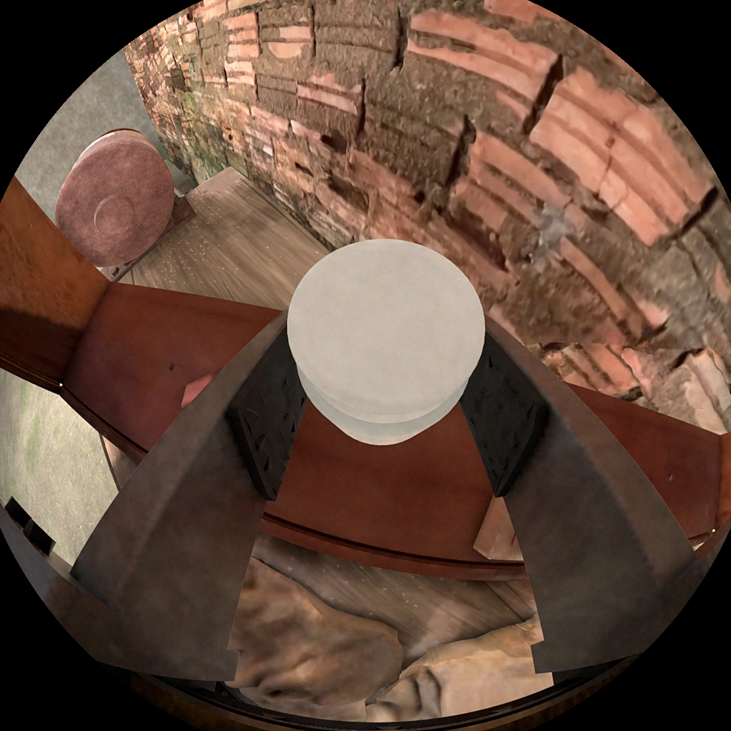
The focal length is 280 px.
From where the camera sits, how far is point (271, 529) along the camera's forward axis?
0.114 metres

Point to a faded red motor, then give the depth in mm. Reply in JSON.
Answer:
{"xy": [129, 208], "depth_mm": 154}

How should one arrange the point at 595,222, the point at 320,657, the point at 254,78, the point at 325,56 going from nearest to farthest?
the point at 320,657
the point at 595,222
the point at 325,56
the point at 254,78

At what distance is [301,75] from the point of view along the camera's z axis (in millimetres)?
317

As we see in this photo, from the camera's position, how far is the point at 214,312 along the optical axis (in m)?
0.159

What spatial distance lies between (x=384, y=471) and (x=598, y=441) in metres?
0.109

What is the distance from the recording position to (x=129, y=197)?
150 millimetres

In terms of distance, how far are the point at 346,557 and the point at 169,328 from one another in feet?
0.587

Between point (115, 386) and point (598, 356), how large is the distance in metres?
0.584

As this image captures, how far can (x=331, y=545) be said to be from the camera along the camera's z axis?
112 mm

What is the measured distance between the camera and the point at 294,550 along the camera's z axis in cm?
14.4

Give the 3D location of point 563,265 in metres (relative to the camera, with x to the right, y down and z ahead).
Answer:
(0.270, -0.137, 0.291)

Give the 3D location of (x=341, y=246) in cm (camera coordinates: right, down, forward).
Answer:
(-7.0, -34.1, 74.2)

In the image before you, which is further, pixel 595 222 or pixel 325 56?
pixel 325 56

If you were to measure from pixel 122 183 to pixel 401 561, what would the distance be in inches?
13.60

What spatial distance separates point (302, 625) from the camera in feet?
0.373

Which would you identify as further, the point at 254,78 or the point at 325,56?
the point at 254,78

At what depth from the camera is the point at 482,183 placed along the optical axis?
302 mm
